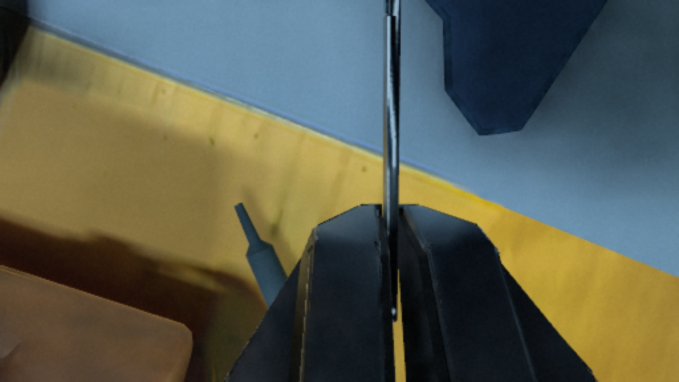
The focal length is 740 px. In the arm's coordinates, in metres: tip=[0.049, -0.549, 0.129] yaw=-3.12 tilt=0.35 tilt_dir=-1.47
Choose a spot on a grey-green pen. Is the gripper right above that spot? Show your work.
Grey-green pen: at (271, 272)
Where the gripper would land: (384, 166)
Offset right in the image ~ -0.024 m
Offset up in the image ~ -0.021 m
Image right, in the arm's axes = (cos(yaw), sin(yaw)) = (cos(-3.12), sin(-3.12)) = (-1.000, -0.022)
Image up, in the arm's axes = (-sin(yaw), cos(yaw)) = (0.022, -1.000)
Move = offset right * image right + offset up * image up = -0.024 * (-1.000, -0.022) + (-0.021) * (0.022, -1.000) = (0.024, 0.022) m
Target = tip + move = (0.049, -0.549) + (0.024, 0.022) = (0.073, -0.527) m
Length of the move = sqrt(0.024**2 + 0.022**2) = 0.033 m
Lined up (within 0.02 m)? 0.033 >= 0.02, so no
